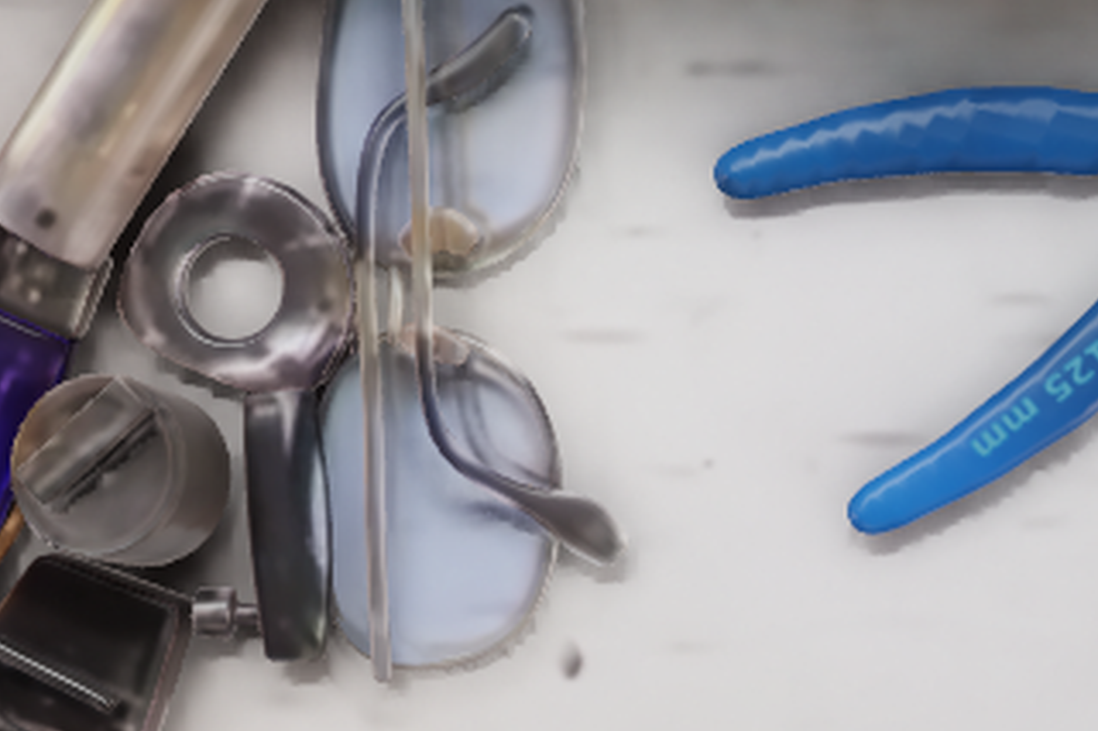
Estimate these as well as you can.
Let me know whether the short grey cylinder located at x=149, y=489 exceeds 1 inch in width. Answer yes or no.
Yes.
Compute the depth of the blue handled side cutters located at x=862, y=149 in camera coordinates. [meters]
0.326
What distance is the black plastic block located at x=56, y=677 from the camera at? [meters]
0.340
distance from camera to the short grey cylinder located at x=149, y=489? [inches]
12.9
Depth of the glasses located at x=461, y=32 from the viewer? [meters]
0.330
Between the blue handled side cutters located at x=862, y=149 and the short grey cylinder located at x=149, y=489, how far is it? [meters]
0.142
